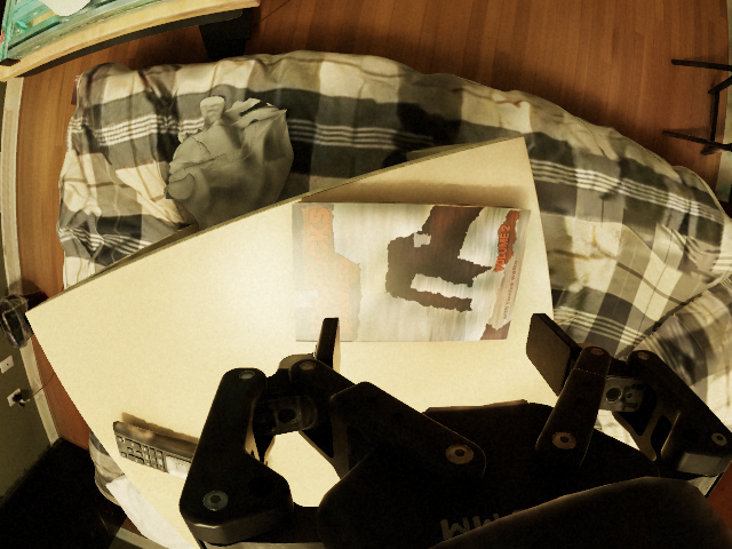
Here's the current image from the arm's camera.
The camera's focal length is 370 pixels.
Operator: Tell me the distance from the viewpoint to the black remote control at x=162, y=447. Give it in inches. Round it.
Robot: From where the picture was taken, the black remote control at x=162, y=447 is about 13 inches away.
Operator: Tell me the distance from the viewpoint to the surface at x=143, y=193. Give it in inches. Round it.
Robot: From where the picture was taken, the surface at x=143, y=193 is about 26 inches away.
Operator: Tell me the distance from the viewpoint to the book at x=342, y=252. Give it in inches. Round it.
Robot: From where the picture was taken, the book at x=342, y=252 is about 10 inches away.
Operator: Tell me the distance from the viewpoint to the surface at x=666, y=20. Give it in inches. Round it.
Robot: From where the picture was taken, the surface at x=666, y=20 is about 40 inches away.
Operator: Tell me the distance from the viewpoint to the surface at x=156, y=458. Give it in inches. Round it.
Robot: From where the picture was taken, the surface at x=156, y=458 is about 13 inches away.
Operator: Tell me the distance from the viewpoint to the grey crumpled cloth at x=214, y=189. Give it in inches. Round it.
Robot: From where the picture was taken, the grey crumpled cloth at x=214, y=189 is about 22 inches away.
